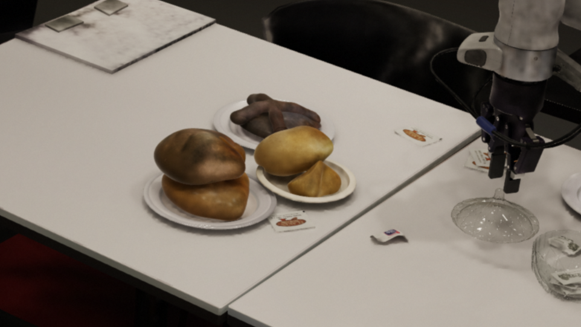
From where the picture was taken, the clear domed lid near x=502, y=215 is about 8.2 ft away.
In camera coordinates, the bread rolls near x=286, y=156 has a depth of 8.3 ft.
In this photo, of the point at x=434, y=314 and the point at x=165, y=304, the one closer to the camera is the point at x=434, y=314.
Relative to the camera, the brown pastries near x=199, y=153 sits at a depth of 8.0 ft.
The point at x=189, y=14 has a depth from the camera of 10.1 ft.
The distance from the camera to the point at x=507, y=124 is 8.0 ft.
